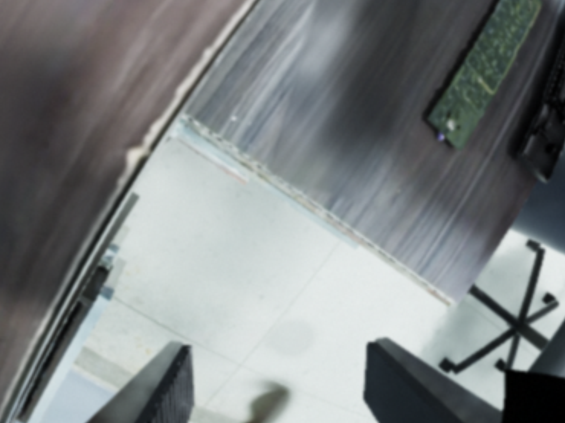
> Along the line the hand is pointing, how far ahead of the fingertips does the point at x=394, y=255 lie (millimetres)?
144 mm
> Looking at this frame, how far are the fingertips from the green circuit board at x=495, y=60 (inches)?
9.9 in
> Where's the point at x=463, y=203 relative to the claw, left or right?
Right
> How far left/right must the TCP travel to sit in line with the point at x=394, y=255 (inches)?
Right: 3.6 in
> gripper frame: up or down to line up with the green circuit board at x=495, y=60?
Up
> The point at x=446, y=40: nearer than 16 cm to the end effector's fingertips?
No
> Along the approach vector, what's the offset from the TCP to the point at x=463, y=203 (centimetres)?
14.1 cm
